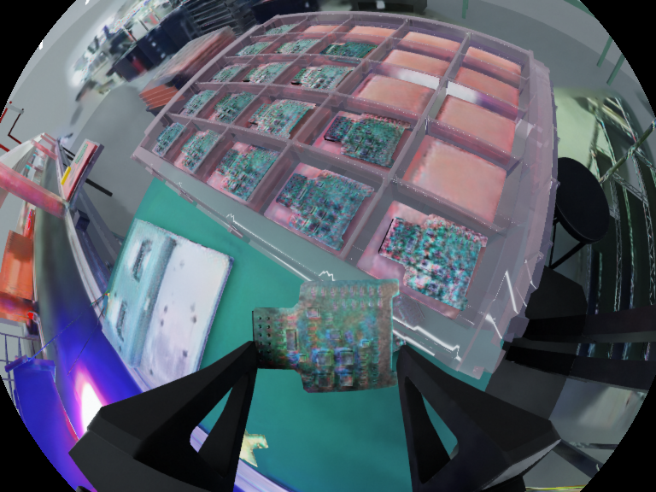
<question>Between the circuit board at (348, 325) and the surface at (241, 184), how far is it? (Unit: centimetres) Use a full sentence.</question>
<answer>The circuit board at (348, 325) lies at a distance from the surface at (241, 184) of about 16.3 cm.</answer>
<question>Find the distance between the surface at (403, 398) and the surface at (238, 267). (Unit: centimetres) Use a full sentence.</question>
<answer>The surface at (238, 267) lies at a distance from the surface at (403, 398) of about 20.4 cm.</answer>
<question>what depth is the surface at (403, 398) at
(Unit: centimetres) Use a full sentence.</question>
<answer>As far as I can tell, the surface at (403, 398) is 8.7 cm from the camera.</answer>
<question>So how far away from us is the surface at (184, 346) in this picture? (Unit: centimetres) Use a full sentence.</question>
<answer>The camera is separated from the surface at (184, 346) by 21.9 cm.</answer>
